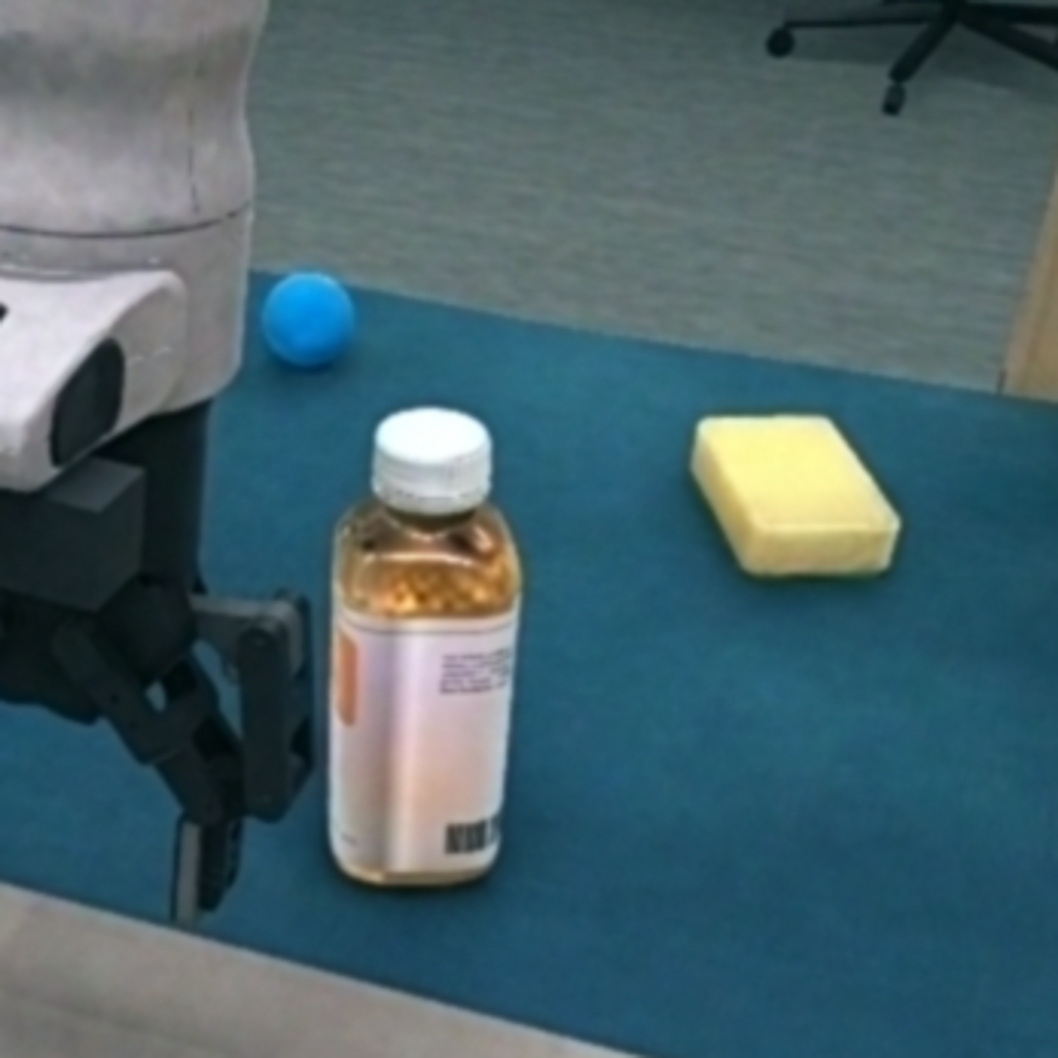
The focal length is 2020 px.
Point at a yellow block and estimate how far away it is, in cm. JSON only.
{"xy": [772, 492], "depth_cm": 95.4}
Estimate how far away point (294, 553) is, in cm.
96.0
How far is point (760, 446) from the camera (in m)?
0.992
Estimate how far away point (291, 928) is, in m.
0.738
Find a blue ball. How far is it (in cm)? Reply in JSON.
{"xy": [294, 309], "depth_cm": 109.7}
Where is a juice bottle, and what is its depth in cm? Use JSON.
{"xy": [394, 602], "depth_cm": 68.2}
